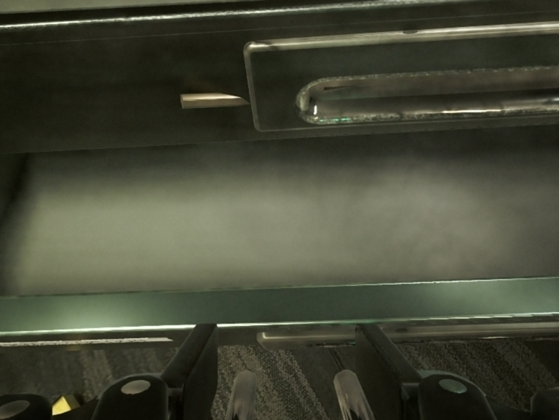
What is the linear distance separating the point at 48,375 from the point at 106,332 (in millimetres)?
908

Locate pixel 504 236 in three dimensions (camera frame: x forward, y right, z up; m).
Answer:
(0.230, 0.157, -0.019)

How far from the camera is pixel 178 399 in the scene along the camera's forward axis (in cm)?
6.9

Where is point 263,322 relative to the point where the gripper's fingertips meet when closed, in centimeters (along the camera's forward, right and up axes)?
(3.1, -0.9, -0.2)

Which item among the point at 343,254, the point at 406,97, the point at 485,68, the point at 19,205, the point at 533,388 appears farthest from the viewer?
the point at 533,388

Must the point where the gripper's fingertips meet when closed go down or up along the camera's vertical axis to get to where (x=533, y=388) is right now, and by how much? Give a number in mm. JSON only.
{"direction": "down", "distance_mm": 367}

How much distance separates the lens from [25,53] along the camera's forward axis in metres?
0.13

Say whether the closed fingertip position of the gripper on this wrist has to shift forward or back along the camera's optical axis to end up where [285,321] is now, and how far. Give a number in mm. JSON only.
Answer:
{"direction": "forward", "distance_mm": 31}

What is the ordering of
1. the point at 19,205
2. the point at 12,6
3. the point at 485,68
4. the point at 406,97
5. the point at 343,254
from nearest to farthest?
the point at 12,6 → the point at 485,68 → the point at 406,97 → the point at 343,254 → the point at 19,205

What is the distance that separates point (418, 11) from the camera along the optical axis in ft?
0.39

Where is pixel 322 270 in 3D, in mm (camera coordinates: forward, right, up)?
(224, 29, -41)

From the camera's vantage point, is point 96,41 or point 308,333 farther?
point 308,333

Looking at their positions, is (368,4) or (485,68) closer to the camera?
(368,4)

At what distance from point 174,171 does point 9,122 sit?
0.11 meters

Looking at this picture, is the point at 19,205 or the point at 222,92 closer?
the point at 222,92

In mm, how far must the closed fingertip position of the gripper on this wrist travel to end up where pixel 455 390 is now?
59

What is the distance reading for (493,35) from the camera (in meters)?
0.12

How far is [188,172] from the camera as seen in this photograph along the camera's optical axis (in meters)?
0.26

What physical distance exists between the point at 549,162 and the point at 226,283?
0.26m

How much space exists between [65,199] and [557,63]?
1.021ft

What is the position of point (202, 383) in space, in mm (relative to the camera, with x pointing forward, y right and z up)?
(86, -20, -45)

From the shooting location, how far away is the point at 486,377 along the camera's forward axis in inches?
30.68

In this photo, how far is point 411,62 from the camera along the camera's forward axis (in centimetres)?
13.5

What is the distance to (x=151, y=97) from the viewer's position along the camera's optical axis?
0.15m

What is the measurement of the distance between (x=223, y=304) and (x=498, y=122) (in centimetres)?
16.8

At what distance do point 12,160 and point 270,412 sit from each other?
73.8cm

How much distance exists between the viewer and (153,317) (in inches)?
5.64
